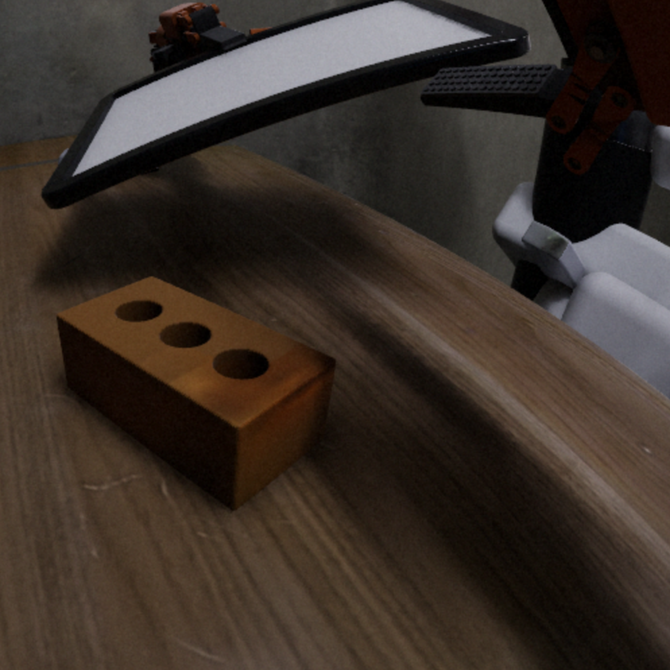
Operator: I'm checking: the small whiteboard near (217, 92) further than 0.2 m from the camera?
1) Yes
2) No
Robot: 1) Yes
Operator: What's the depth of the orange block near (140, 348) in this frame?
1) 0.335 m
2) 0.178 m
3) 1.186 m
4) 0.630 m
Robot: 2) 0.178 m
Operator: whether the spot at (368, 147) is farther from the viewer than the spot at (581, 403)
1) Yes
2) No
Robot: 1) Yes
Operator: Quick one: depth of the spot at (330, 531)?
1) 0.168 m
2) 0.043 m
3) 0.085 m
4) 0.022 m
Robot: 1) 0.168 m
Operator: For this image, determine the depth of the spot at (441, 146).
1) 1.244 m
2) 0.600 m
3) 0.289 m
Robot: 1) 1.244 m
Operator: Going by depth from the camera, is the spot at (515, 384) the nearer one relative to the spot at (322, 638)?
1) Yes
2) No
Robot: 2) No
